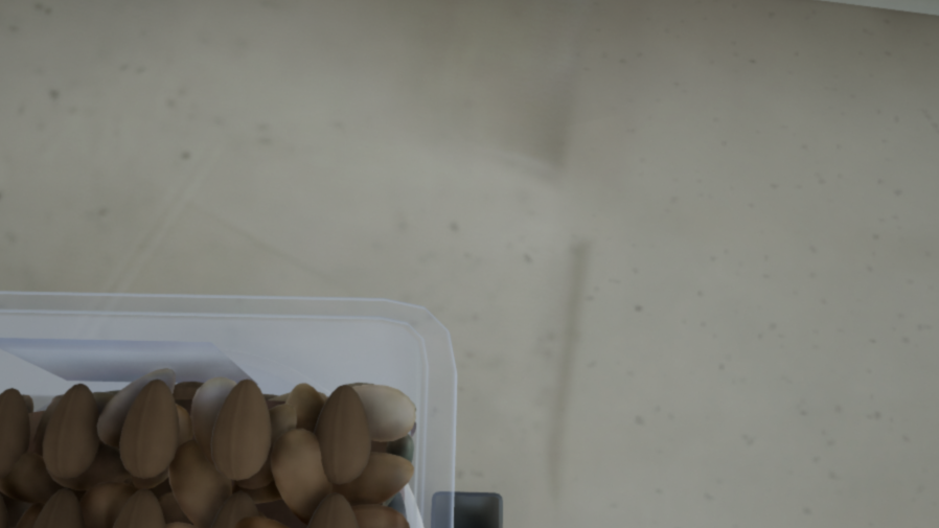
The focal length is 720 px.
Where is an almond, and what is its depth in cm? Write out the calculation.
Position in the image: (237, 449)
Endpoints: (231, 478), (255, 383)
Size in pixels = √((255 - 231)² + (478 - 383)²) = 98 px
Actual size ≈ 2.3 cm
Distance = focal length · actual size / size in pixels = 720 · 2.3 / 98 = 16.9 cm
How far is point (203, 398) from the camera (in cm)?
17.6
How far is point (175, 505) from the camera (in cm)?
17.3
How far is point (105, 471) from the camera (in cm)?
18.1
